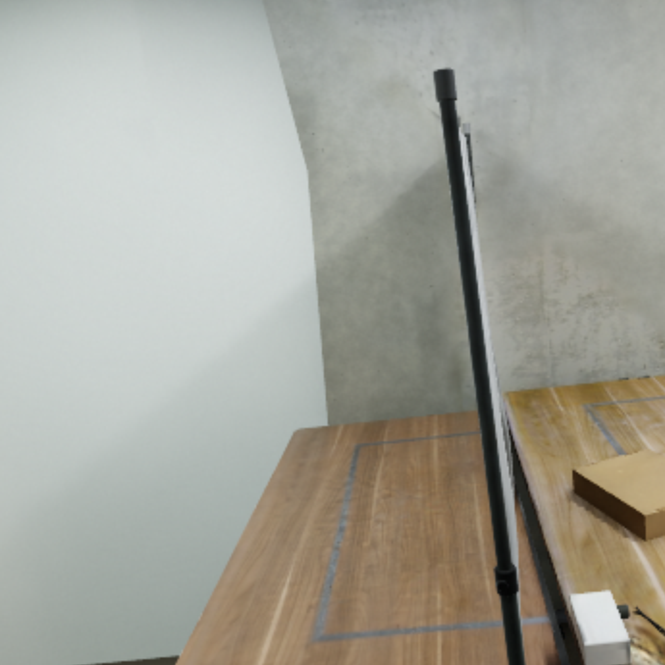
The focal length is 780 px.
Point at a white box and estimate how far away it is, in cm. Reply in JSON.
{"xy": [604, 635], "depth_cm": 121.7}
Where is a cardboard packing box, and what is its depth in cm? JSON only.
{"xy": [646, 480], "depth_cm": 171.1}
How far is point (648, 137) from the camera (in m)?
2.51
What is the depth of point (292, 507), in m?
2.03
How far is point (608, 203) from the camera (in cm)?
254.5
